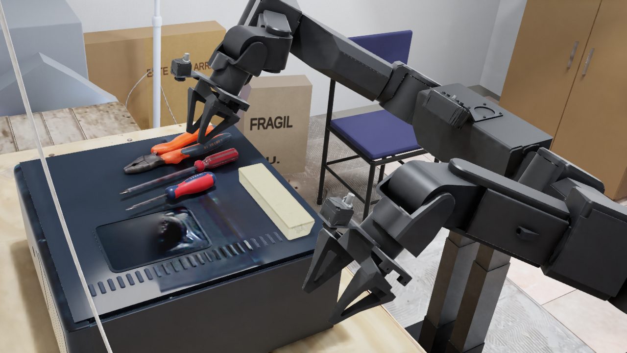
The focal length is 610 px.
How long would a straight line from the long beige block @ (262, 191) to the red handled long screwdriver @ (200, 165) be, in inches? 5.5 inches.
is the long beige block thinner than 4 inches across Yes.
Say the depth of the red handled long screwdriver @ (200, 165). Measure in inches. 41.6 inches.
Which is more close to camera, the long beige block or the chair @ (370, 139)? The long beige block.
